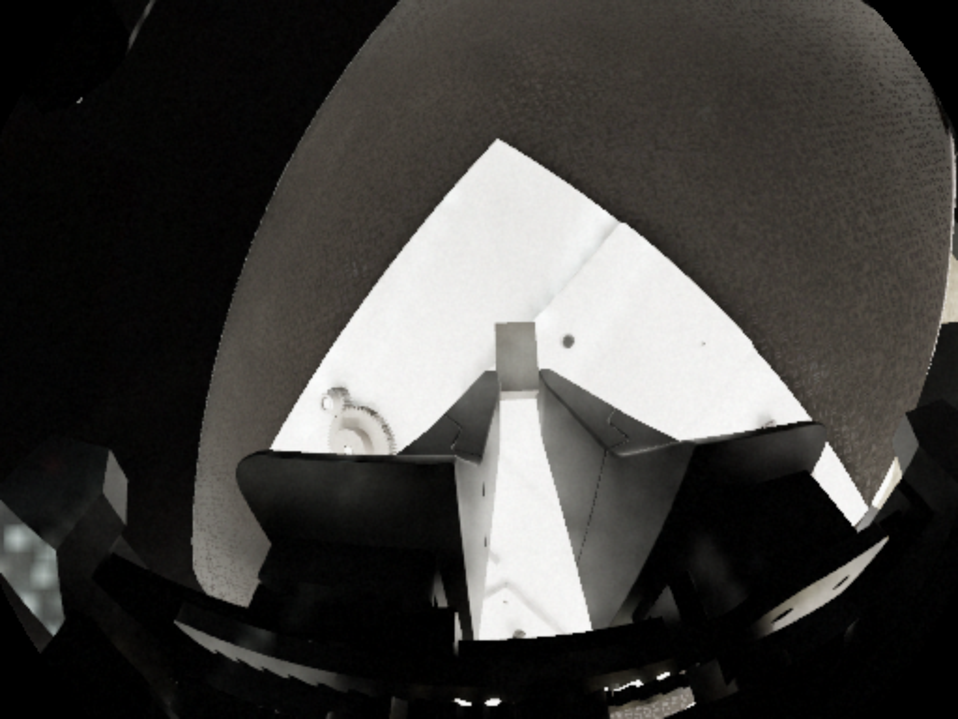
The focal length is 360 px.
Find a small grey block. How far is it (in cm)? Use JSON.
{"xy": [517, 362], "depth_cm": 10.5}
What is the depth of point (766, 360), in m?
0.176
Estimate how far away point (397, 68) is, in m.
0.271
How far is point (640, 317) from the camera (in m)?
0.187
